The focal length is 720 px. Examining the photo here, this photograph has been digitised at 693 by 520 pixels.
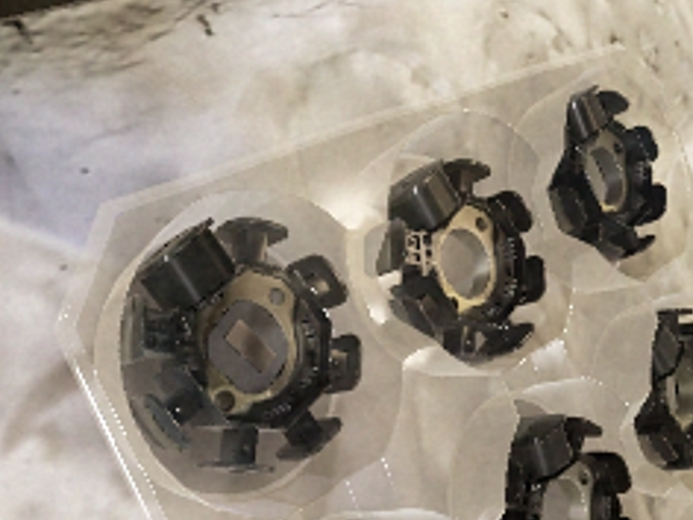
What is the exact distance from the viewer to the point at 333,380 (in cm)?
25.6

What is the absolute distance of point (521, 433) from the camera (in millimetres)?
302

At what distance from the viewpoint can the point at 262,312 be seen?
0.771 feet

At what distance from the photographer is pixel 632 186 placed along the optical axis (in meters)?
0.39

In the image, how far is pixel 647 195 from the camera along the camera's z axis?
0.39 m

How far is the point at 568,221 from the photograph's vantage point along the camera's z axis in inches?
13.99

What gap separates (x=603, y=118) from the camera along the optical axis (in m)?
0.37

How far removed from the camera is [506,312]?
304 millimetres
